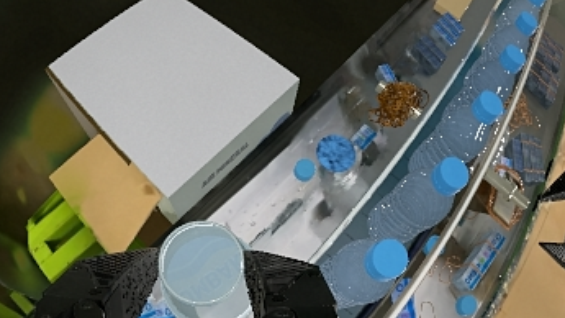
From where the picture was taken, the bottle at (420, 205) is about 33.7 centimetres away.
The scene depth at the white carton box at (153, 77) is 54.4 centimetres.
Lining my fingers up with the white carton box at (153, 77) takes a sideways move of 10.5 centimetres to the left.
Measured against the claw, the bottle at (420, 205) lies right.
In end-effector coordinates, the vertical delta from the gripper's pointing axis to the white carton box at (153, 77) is 14.0 centimetres up.
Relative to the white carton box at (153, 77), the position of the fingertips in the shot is lower.
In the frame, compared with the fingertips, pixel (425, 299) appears lower.
